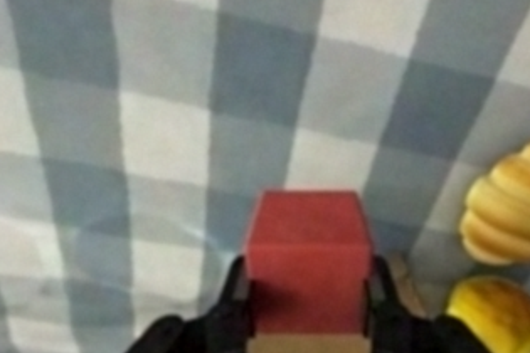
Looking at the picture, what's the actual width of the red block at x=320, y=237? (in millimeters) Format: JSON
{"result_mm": 48}
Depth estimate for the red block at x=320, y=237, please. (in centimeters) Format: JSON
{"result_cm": 12.3}
